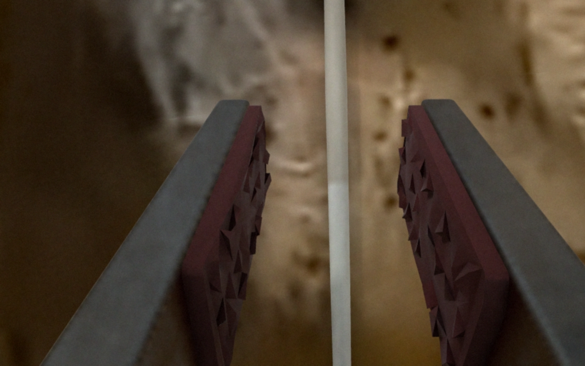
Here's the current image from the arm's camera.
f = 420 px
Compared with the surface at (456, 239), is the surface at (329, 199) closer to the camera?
nope
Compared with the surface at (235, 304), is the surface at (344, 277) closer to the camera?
nope
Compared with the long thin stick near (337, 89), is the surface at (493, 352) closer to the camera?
yep
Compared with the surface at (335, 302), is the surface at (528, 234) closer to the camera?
yep
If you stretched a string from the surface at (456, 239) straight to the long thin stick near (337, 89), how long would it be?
The vector from the surface at (456, 239) to the long thin stick near (337, 89) has a length of 5.7 cm.
